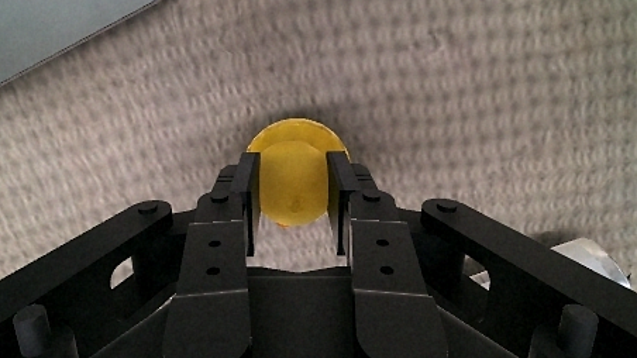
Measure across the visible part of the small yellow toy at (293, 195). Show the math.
True span ~ 3.1 cm
Opposite edges: (293, 141), (293, 225)
Span in the image = 225 - 141 = 84 px
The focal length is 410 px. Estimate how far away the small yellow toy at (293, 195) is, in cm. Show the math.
Depth = focal length * true span / span in the image = 410 * 3.1 / 84 = 15.1 cm
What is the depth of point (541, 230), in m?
0.205
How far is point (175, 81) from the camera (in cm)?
18.6
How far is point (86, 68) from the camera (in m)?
0.185
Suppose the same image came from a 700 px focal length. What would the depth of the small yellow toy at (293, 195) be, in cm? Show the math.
Depth = focal length * true span / span in the image = 700 * 3.1 / 84 = 25.8 cm
